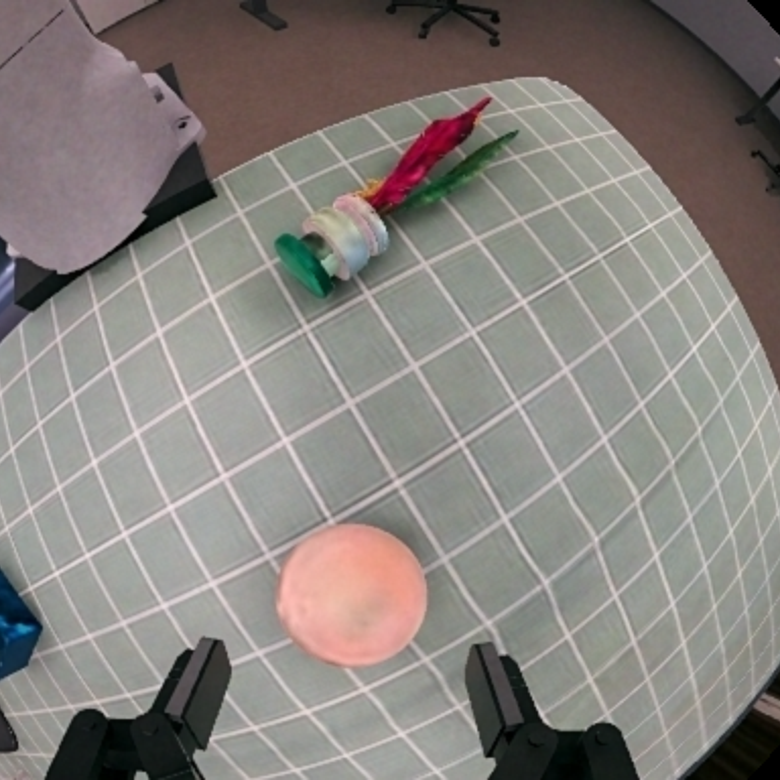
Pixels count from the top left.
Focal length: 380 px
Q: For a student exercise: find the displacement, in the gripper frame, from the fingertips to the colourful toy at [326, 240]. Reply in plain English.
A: Should be 12 mm to the left, 154 mm up and 88 mm forward.
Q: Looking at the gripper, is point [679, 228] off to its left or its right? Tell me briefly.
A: Right for point [679, 228].
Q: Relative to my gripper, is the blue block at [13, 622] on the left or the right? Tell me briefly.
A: Left.
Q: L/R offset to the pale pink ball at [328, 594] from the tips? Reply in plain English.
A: For the pale pink ball at [328, 594]: 6 mm to the left.
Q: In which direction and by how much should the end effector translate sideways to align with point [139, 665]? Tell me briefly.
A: Maybe 135 mm to the left.
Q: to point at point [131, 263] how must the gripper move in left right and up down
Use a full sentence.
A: The move is 149 mm to the left and 161 mm up.
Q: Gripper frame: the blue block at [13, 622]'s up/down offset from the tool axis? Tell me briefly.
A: Go 70 mm down.
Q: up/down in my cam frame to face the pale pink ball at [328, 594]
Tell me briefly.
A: Up from the camera's view.
